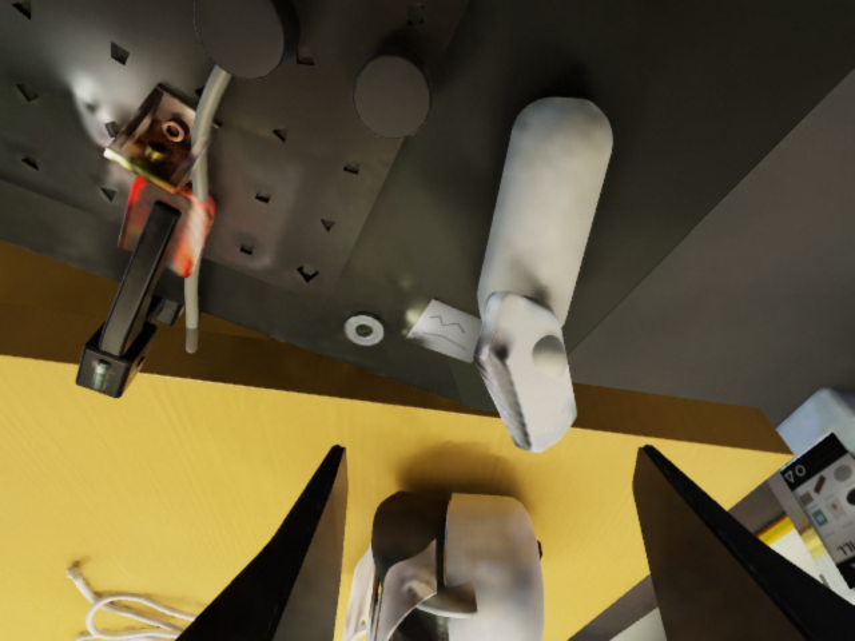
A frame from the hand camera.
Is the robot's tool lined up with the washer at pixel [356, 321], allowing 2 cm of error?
No.
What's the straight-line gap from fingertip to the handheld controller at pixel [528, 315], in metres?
0.066 m.
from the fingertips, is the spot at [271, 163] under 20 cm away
Yes.
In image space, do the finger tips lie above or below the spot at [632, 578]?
Above.
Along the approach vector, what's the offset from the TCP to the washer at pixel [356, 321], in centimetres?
11.9 cm.
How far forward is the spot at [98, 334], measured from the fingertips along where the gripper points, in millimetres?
82 mm.
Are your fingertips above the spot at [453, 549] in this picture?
Yes.
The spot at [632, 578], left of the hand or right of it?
Right.
